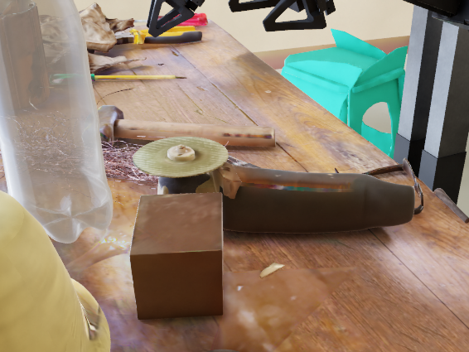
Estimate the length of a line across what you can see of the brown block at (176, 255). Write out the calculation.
Actual size ≈ 8.6 cm
Edge pixels: (129, 257), (223, 254)
Size in the image = √((223 - 129)² + (257 - 254)²) = 94 px
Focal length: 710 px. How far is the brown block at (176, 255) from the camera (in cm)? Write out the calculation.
Depth = focal length × actual size / size in the image = 710 × 8.6 / 94 = 65.0 cm
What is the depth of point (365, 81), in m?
2.214
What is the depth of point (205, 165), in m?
0.774
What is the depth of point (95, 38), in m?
1.314
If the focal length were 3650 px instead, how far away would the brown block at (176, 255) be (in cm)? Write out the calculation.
Depth = focal length × actual size / size in the image = 3650 × 8.6 / 94 = 333.9 cm
